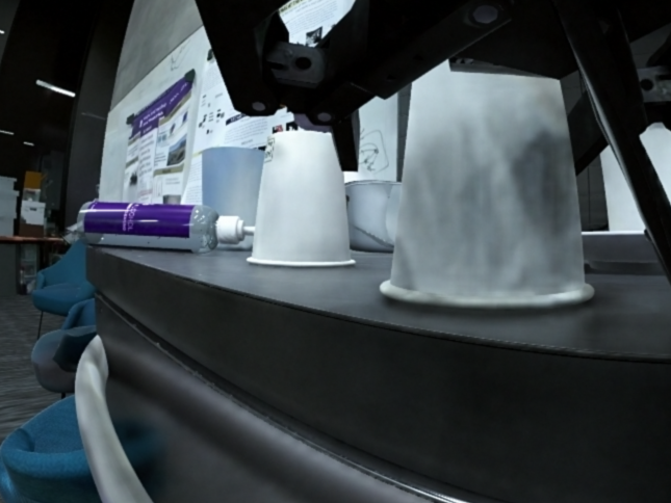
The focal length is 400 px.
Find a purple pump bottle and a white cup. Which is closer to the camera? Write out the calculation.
Purple pump bottle: at (186, 224), depth ≈ 34.2 cm
White cup: at (523, 247), depth ≈ 11.0 cm
Depths: 11.0 < 34.2
Closer: white cup
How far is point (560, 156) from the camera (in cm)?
11.9
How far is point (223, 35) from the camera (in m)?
0.080
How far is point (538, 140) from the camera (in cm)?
11.6
